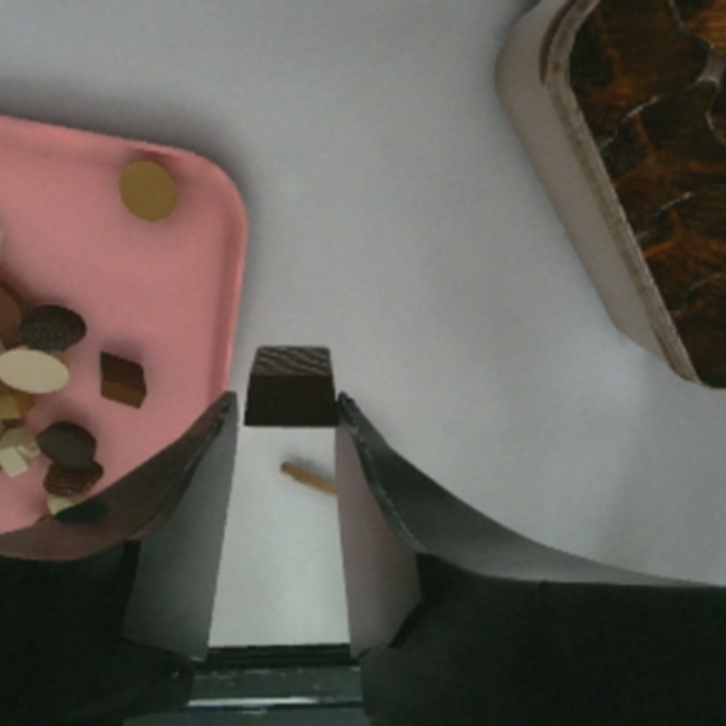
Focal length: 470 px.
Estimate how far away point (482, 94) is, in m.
0.212
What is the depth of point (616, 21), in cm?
18.4
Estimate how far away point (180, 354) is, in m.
0.275
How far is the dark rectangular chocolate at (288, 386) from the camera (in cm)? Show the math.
True span ≈ 2.4 cm
Edge pixels: (247, 386), (335, 386)
Span in the image = 335 - 247 = 88 px
Distance = focal length * true span / span in the image = 470 * 2.4 / 88 = 12.8 cm
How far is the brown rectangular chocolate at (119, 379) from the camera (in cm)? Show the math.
True span ≈ 2.7 cm
Edge pixels: (98, 373), (145, 388)
Span in the image = sqrt((145 - 98)^2 + (388 - 373)^2) = 49 px
Distance = focal length * true span / span in the image = 470 * 2.7 / 49 = 25.9 cm
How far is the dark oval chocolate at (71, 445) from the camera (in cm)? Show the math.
True span ≈ 3.5 cm
Edge pixels: (41, 431), (95, 457)
Span in the image = sqrt((95 - 41)^2 + (457 - 431)^2) = 60 px
Distance = focal length * true span / span in the image = 470 * 3.5 / 60 = 27.4 cm
